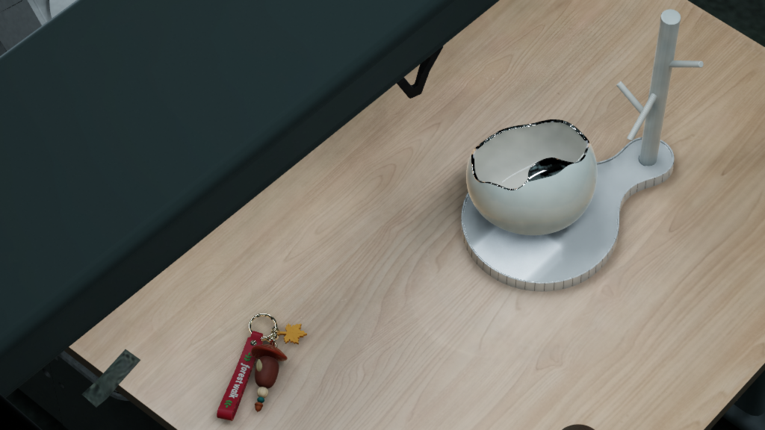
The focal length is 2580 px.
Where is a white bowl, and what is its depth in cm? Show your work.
Location: (559, 162)
Endpoints: (468, 191), (596, 167)
Size in the image = sqrt((596 - 468)^2 + (191 - 167)^2) = 130 px
Real size: about 13.6 cm
Distance from the camera = focal length * real size / size in the image = 2580 * 13.6 / 130 = 269.9 cm
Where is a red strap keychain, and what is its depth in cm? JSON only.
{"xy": [226, 407], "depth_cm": 261.3}
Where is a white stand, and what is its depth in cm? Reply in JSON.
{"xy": [583, 244], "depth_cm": 272.9}
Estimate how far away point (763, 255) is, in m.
2.734
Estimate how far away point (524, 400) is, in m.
2.631
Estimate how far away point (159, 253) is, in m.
0.982
